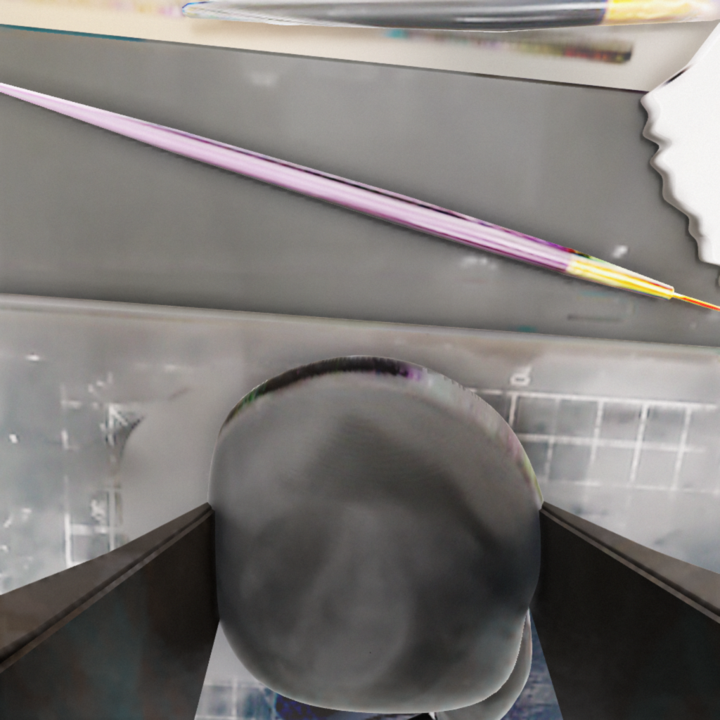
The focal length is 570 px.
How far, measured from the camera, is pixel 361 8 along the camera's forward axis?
12.7 cm

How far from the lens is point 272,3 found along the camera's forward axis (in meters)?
0.126

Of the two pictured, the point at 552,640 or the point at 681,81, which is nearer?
the point at 552,640

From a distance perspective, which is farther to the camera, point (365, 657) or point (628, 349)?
point (628, 349)

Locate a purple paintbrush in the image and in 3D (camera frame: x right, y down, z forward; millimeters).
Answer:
(548,259), at (40, -21, 120)

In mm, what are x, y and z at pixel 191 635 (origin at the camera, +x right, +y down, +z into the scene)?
(-26, 42, 87)

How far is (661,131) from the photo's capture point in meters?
0.116

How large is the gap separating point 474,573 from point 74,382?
96 mm

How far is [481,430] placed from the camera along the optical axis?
95 millimetres

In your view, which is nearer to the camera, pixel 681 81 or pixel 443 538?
pixel 443 538

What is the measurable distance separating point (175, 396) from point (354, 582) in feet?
0.213

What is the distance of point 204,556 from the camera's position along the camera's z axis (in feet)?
0.302

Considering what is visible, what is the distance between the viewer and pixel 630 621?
0.068 metres

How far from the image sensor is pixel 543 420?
0.428 feet

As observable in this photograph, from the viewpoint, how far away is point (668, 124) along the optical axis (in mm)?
116

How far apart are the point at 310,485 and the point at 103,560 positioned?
3.1 cm

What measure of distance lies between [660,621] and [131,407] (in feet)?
0.360

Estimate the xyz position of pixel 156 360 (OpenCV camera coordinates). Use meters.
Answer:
(-0.046, 0.000, 0.127)
